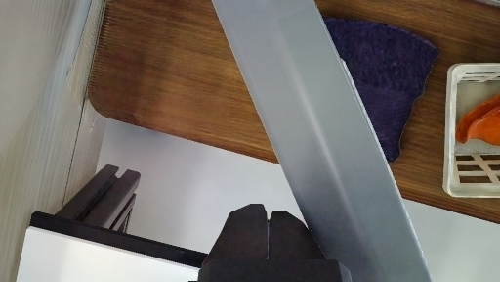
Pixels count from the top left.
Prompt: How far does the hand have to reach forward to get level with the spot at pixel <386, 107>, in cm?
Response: 28.3 cm

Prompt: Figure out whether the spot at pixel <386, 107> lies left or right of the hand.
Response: right

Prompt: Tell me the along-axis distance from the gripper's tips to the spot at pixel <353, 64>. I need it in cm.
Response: 29.7 cm

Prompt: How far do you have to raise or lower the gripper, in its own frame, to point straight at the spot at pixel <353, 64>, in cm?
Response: 6.1 cm down

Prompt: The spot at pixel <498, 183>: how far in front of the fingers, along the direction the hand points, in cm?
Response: 23.2 cm

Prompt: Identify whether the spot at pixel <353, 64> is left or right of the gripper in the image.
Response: right

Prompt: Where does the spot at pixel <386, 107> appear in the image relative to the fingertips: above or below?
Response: above

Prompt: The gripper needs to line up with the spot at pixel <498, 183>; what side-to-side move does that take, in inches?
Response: 7.2 in to the right

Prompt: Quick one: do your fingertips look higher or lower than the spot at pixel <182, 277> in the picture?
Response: higher

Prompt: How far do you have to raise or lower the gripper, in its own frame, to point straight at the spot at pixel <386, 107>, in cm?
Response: 9.2 cm down

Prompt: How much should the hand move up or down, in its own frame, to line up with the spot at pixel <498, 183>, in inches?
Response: 5.2 in down

